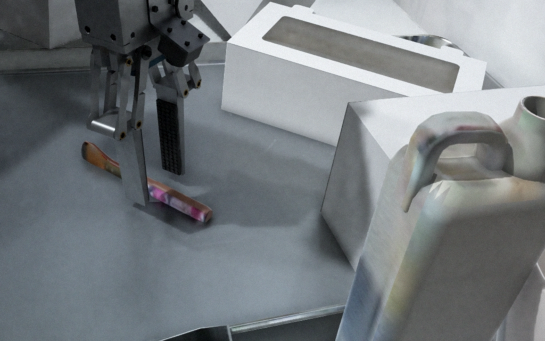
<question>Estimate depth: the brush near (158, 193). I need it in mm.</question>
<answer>Looks like 528 millimetres.</answer>
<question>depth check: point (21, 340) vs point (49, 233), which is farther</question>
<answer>Probably point (49, 233).</answer>
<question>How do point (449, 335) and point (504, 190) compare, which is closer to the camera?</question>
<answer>Point (504, 190) is nearer.</answer>
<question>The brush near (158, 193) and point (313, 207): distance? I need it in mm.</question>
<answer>I'd say 140 millimetres.</answer>
